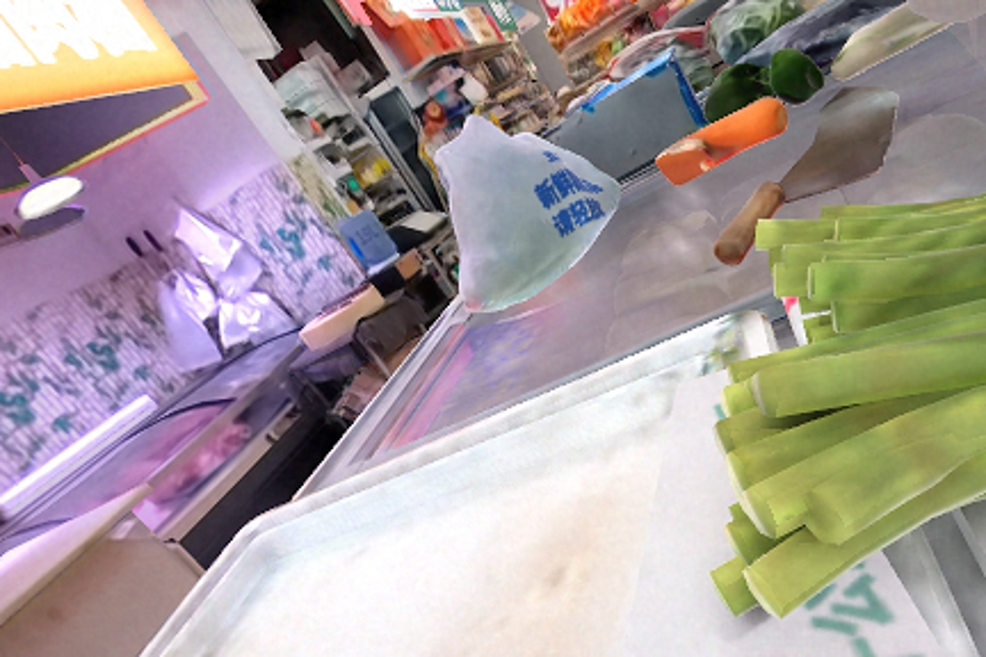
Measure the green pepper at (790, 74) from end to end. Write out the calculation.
True size ≈ 8.3 cm
Opposite edges: (771, 55), (812, 95)
Size in the image = √((812 − 771)² + (95 − 55)²) = 57 px
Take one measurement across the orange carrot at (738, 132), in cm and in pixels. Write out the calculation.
True size ≈ 17.3 cm
Opposite edges: (662, 172), (784, 109)
Size in the image = √((784 − 662)² + (172 − 109)²) = 137 px
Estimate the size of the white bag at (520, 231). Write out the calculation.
True size ≈ 21.7 cm
Opposite edges: (435, 169), (570, 267)
Size in the image = √((570 − 435)² + (267 − 169)²) = 167 px
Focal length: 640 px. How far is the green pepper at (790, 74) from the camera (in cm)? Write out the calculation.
Distance = focal length × true size ÷ size in the image = 640 × 8.3 ÷ 57 = 93.2 cm
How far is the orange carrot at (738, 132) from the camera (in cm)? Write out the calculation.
Distance = focal length × true size ÷ size in the image = 640 × 17.3 ÷ 137 = 80.8 cm
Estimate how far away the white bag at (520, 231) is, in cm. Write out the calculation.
Distance = focal length × true size ÷ size in the image = 640 × 21.7 ÷ 167 = 83.2 cm
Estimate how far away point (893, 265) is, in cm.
23.8
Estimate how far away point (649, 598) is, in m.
0.222
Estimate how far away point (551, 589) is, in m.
0.308
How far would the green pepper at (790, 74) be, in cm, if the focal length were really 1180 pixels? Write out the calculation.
Distance = focal length × true size ÷ size in the image = 1180 × 8.3 ÷ 57 = 171.8 cm
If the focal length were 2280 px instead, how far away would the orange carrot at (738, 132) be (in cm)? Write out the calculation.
Distance = focal length × true size ÷ size in the image = 2280 × 17.3 ÷ 137 = 287.9 cm
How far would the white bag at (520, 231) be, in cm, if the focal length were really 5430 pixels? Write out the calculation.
Distance = focal length × true size ÷ size in the image = 5430 × 21.7 ÷ 167 = 705.6 cm
